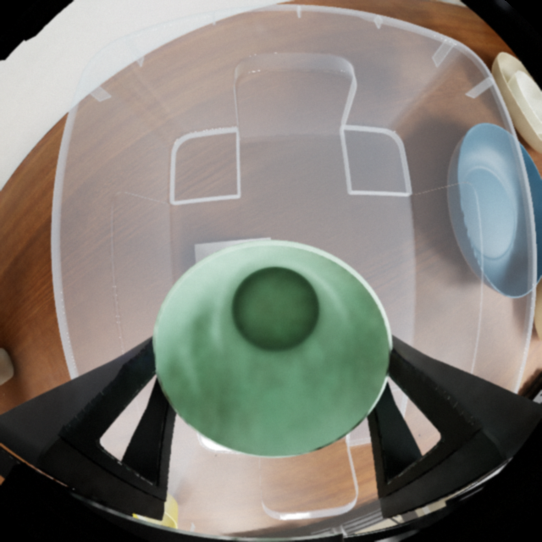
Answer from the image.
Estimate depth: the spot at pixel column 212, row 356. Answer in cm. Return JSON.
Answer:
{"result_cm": 11.0}
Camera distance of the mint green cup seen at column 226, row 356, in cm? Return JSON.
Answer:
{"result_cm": 12.2}
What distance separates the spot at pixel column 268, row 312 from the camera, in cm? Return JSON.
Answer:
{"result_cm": 15.1}
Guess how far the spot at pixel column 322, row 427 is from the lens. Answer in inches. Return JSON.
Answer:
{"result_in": 3.1}
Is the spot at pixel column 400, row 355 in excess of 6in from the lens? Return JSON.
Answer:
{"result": false}
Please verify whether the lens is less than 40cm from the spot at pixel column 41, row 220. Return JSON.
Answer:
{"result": true}
